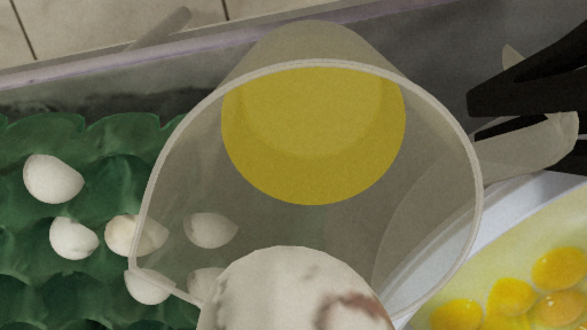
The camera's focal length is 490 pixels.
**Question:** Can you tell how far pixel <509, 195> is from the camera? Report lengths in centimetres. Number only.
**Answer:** 20.9

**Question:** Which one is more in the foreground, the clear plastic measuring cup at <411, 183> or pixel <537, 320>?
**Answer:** clear plastic measuring cup at <411, 183>

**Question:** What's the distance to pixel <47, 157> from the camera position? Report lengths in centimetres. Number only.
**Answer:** 33.2

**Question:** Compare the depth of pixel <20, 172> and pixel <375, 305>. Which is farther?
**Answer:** pixel <20, 172>

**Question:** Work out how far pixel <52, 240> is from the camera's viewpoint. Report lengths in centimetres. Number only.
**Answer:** 35.7

